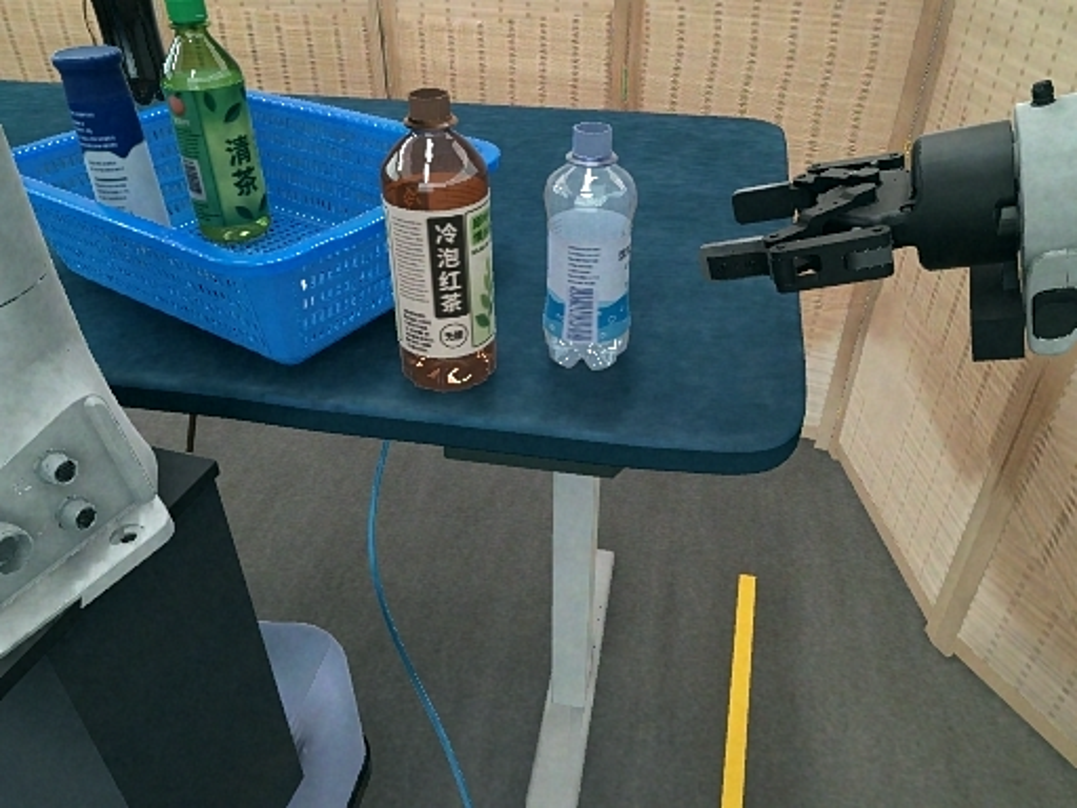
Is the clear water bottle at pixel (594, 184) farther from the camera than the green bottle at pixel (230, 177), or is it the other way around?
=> The green bottle.
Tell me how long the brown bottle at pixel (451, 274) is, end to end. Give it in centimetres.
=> 18.9cm.
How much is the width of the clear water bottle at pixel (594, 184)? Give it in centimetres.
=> 5.3cm.
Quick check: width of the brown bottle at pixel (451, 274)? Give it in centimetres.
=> 6.4cm.
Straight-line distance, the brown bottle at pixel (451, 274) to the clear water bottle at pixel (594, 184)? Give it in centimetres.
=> 10.5cm.
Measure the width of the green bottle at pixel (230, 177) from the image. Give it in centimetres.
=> 6.4cm.
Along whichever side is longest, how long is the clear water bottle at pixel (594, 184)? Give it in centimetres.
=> 16.2cm.
